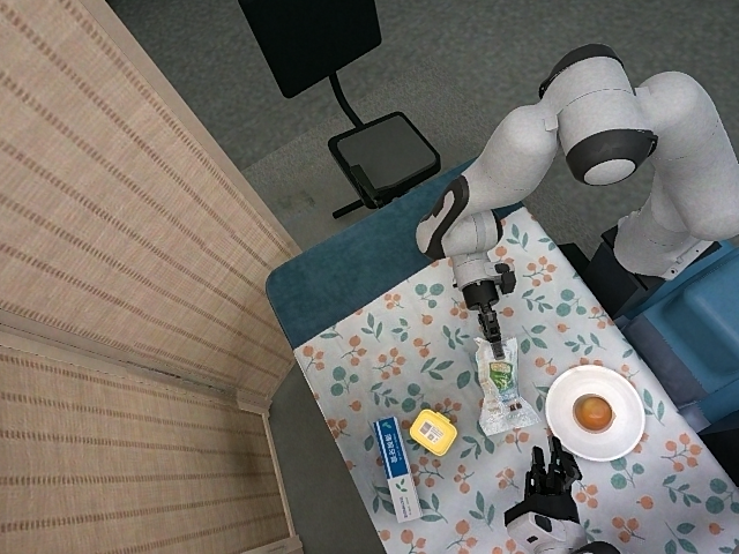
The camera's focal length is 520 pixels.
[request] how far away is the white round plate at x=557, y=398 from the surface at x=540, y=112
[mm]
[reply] 667mm or so.
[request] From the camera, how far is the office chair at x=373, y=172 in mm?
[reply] Around 1759mm.
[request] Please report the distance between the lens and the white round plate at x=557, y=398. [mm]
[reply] The white round plate at x=557, y=398 sits about 1170mm away.
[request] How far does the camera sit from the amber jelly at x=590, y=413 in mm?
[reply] Maybe 1104mm.
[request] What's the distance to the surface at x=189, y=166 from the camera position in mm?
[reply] Roughly 1075mm from the viewpoint.
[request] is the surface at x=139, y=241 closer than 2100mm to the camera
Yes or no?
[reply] Yes
